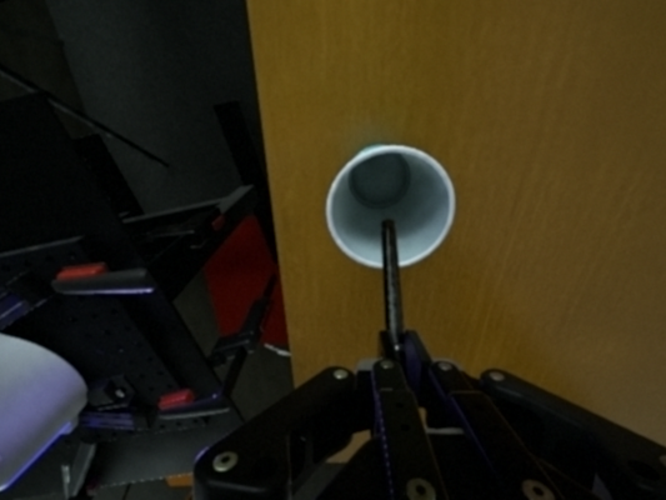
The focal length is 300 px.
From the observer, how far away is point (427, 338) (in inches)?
17.32

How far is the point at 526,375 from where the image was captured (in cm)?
46.6

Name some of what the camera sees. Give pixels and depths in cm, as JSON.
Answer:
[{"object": "black pen", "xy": [389, 235], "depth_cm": 19.5}, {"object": "blue cup", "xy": [421, 195], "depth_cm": 28.3}]

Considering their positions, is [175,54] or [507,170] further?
[175,54]

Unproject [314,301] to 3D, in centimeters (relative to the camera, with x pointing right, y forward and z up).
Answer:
(-2.3, 42.0, -7.2)

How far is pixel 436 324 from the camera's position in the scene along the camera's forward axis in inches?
16.82

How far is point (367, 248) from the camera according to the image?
263 mm

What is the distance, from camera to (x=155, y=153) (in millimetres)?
1075

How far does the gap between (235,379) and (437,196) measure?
353 mm

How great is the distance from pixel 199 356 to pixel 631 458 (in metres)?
0.429

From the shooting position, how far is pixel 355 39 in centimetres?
27.8

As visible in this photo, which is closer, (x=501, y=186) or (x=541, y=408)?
(x=541, y=408)

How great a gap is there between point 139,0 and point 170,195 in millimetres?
561

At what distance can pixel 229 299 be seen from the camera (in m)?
1.343

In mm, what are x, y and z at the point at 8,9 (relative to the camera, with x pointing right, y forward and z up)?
(-896, 920, 670)

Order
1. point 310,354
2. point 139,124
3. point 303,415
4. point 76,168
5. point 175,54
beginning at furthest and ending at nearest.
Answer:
point 139,124, point 175,54, point 310,354, point 76,168, point 303,415

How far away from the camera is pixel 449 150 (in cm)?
31.7

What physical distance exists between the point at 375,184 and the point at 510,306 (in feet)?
0.878
